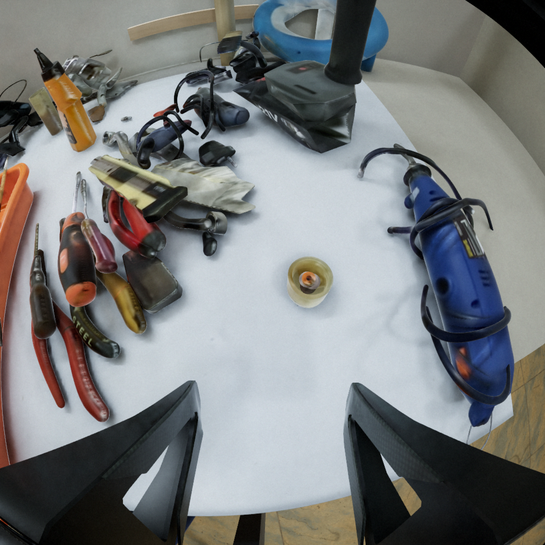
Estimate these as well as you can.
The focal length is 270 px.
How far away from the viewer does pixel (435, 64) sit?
38.5 cm
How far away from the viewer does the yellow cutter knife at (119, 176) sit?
19.6 cm
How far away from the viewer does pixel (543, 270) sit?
20.4 cm
